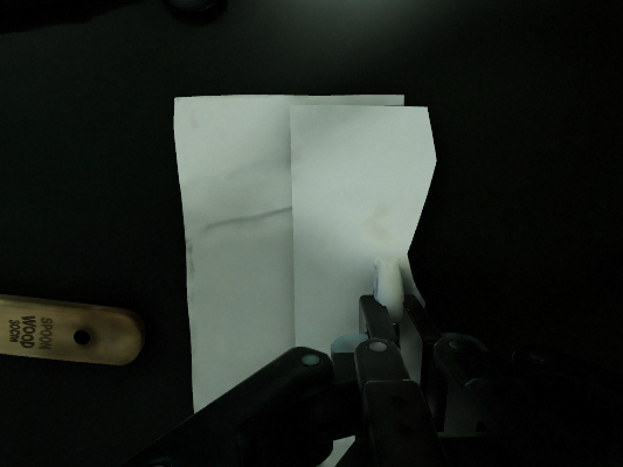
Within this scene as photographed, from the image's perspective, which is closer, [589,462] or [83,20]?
[589,462]

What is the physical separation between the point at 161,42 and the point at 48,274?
9.6 centimetres

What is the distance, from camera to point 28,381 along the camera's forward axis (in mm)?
186

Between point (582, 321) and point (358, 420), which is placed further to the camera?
point (582, 321)

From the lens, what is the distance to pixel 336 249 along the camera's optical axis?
6.59 inches

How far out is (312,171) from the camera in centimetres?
16.2

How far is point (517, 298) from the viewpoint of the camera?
0.602 feet

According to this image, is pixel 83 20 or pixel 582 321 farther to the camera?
pixel 582 321

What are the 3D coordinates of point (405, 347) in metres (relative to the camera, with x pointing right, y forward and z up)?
(0.031, 0.154, -0.037)

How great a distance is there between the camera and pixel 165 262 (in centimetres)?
17.5

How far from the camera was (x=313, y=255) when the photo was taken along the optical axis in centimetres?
16.9

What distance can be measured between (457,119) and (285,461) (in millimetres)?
123

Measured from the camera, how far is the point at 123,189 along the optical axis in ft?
0.55

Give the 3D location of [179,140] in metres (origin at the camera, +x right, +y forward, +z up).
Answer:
(-0.046, 0.162, 0.032)

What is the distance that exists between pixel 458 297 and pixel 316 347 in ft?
0.19

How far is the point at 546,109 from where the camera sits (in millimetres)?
166

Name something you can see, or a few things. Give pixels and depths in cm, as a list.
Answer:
- wooden spoon (12, 328): 16.9 cm

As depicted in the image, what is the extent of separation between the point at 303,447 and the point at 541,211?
12.1cm
